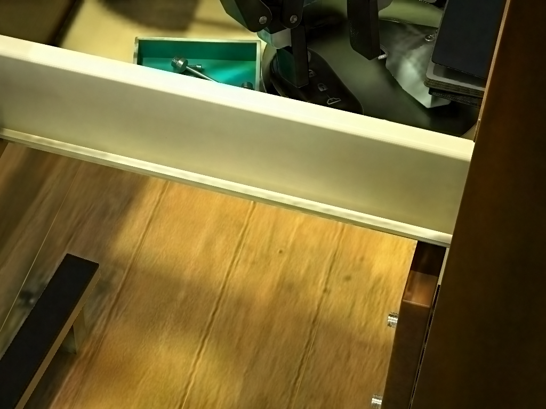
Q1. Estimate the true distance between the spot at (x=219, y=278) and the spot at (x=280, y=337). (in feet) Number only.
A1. 0.4

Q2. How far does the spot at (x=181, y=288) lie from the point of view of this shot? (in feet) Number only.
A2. 6.1

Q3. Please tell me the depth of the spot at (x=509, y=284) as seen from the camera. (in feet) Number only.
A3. 2.1

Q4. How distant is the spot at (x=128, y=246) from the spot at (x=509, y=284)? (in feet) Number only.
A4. 4.3

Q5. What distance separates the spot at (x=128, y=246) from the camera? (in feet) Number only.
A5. 6.3

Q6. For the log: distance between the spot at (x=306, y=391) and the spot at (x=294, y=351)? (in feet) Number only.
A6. 0.2

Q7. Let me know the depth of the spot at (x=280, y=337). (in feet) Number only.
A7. 6.0

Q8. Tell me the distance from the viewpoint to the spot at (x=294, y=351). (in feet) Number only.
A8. 5.9

